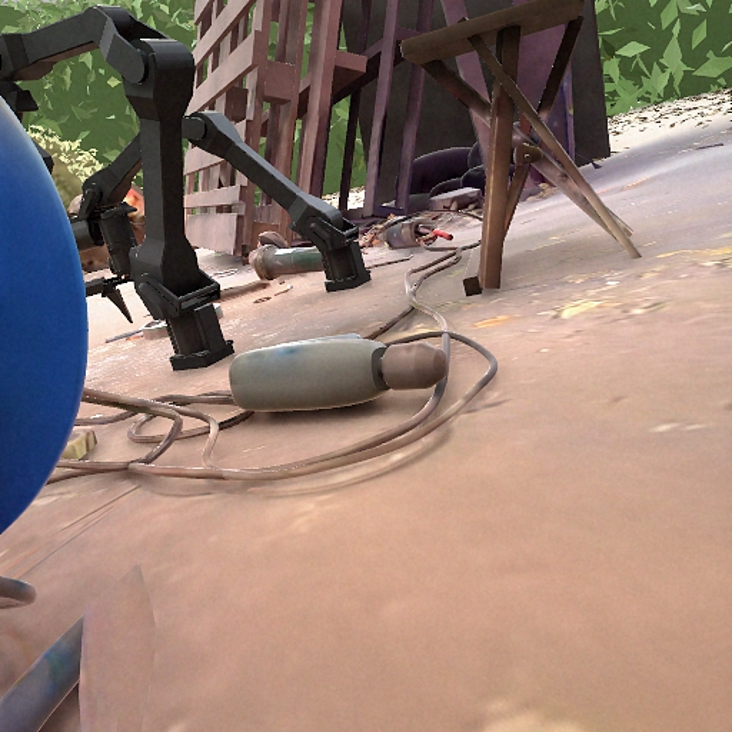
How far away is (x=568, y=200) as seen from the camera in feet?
5.747

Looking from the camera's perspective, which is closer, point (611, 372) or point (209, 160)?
point (611, 372)

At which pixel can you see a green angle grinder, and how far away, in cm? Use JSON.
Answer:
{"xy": [285, 263], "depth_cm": 169.4}

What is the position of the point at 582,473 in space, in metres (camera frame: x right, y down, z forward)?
(0.121, 0.060, 0.417)

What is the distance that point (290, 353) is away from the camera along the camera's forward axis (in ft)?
2.084

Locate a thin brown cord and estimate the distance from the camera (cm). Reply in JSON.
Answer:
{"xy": [176, 431], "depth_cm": 62.8}

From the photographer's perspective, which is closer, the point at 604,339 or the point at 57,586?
the point at 57,586

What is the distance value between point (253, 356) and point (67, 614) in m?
0.291

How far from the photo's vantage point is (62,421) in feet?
1.179

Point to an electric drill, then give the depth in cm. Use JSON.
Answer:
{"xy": [319, 383], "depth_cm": 61.7}

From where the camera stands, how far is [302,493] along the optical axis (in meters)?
0.495

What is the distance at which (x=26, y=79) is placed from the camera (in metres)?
0.996

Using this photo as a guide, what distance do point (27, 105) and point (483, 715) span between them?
3.313ft

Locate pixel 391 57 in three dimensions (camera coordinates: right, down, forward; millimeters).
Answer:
(67, -824, 2002)

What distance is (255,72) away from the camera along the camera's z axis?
2053 millimetres

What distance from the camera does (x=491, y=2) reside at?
8.265 feet

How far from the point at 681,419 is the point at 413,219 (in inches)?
45.35

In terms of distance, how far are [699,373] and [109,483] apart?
0.464 metres

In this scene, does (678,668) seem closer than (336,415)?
Yes

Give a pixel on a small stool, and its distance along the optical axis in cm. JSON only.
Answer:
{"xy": [432, 50], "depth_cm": 93.8}

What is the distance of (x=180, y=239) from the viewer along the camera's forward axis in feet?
3.162
